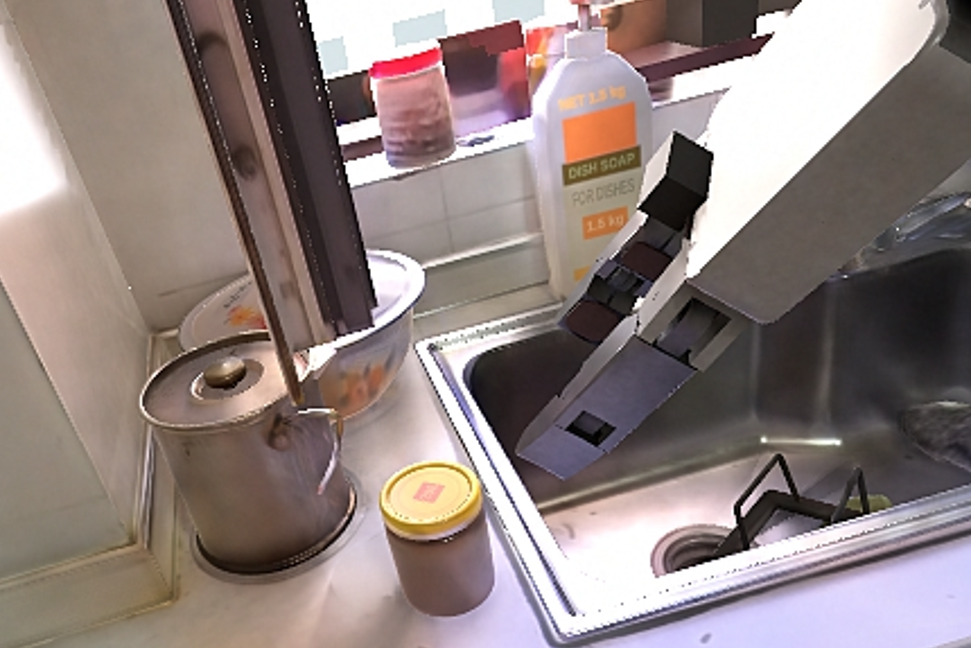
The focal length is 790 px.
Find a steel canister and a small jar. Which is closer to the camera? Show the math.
Steel canister: pixel (247, 502), depth ≈ 57.1 cm
Small jar: pixel (427, 565), depth ≈ 50.3 cm
Compare the depths: 50.3 < 57.1
Answer: small jar
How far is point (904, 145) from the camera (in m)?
0.265
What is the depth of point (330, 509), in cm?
61.3
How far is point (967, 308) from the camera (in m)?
0.841
